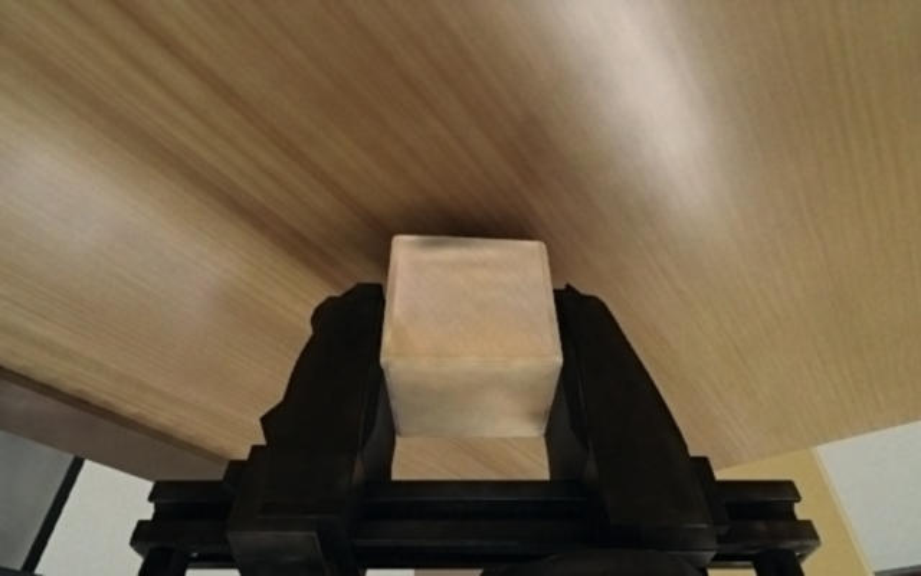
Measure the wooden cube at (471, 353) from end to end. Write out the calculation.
Real span ≈ 4.0 cm
Opposite edges: (471, 237), (471, 437)
Span in pixels = 437 - 237 = 200 px
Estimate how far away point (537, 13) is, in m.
0.089
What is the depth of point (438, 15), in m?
0.089
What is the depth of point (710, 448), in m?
0.209
